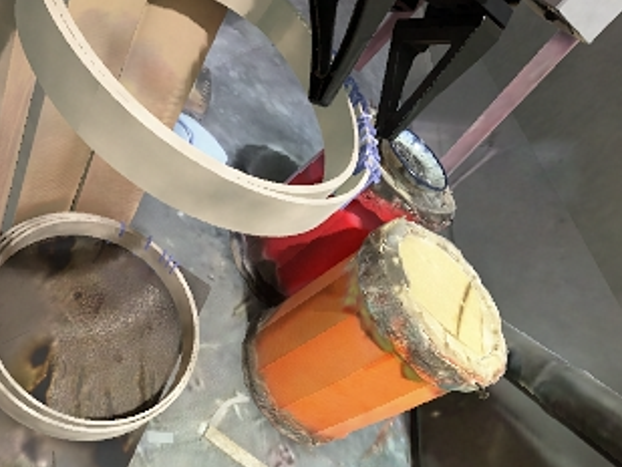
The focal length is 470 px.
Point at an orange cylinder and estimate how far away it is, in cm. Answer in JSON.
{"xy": [345, 373], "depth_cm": 47.0}
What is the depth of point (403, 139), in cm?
57.7
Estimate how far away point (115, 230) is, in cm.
42.6
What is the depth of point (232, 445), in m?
0.507
